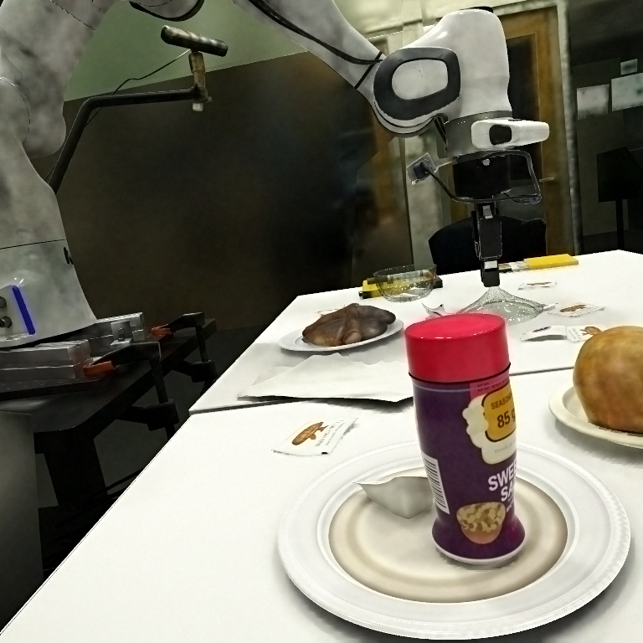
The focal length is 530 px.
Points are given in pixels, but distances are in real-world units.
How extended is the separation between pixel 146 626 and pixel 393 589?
0.13m

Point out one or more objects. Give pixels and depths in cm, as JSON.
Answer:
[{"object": "white napkin", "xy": [376, 384], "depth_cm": 56.2}, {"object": "red-capped purple bottle", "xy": [480, 470], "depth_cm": 25.4}, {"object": "glass vessel", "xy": [405, 290], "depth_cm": 98.9}]

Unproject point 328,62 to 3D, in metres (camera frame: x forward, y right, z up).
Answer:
(0.794, 0.011, 0.387)

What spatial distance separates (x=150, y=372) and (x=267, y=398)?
0.27m

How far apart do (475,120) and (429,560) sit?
573 mm

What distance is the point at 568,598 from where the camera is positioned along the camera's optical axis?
22.6 centimetres

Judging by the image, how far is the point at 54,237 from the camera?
0.82 m

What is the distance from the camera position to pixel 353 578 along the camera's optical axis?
0.27 metres

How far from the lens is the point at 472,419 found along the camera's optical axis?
0.25m

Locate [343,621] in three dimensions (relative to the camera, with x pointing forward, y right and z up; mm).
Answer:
(250, 10, -141)

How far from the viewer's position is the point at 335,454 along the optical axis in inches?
16.69

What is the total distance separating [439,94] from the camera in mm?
669

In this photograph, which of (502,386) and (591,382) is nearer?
(502,386)

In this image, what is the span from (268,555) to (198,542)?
0.05 meters

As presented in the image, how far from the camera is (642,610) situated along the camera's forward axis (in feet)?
0.75

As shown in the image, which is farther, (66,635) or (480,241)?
(480,241)

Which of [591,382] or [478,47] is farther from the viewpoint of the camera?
[478,47]

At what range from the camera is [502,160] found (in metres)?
0.70
